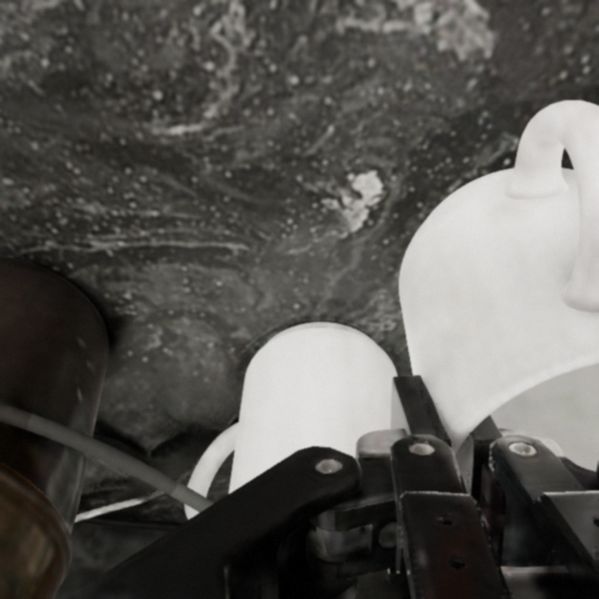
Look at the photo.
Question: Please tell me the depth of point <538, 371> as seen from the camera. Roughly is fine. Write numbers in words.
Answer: thirteen centimetres

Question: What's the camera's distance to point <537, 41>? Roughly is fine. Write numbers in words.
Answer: twenty-three centimetres

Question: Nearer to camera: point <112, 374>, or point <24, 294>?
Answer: point <24, 294>

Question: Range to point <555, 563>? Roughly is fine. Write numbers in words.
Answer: ten centimetres

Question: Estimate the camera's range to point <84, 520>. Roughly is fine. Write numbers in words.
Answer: forty centimetres

